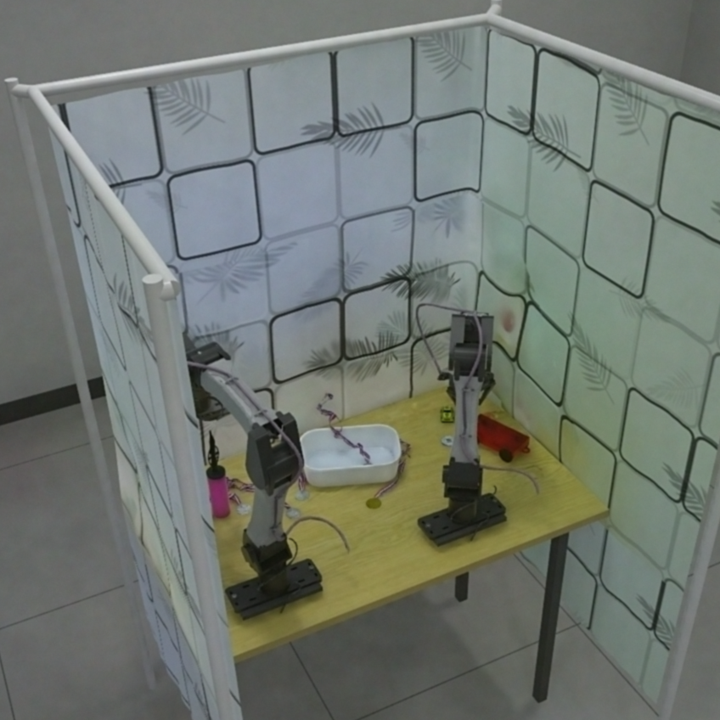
camera to the point at (64, 261) longer than camera to the pink hand pump @ (222, 509)?
=> Yes.
Of the point at (327, 590) and the point at (395, 423), which has the smaller depth?
=> The point at (327, 590).
Please tell me the depth of the point at (305, 556) as seen from the camera. Report lengths in meters.
=> About 2.13 metres.
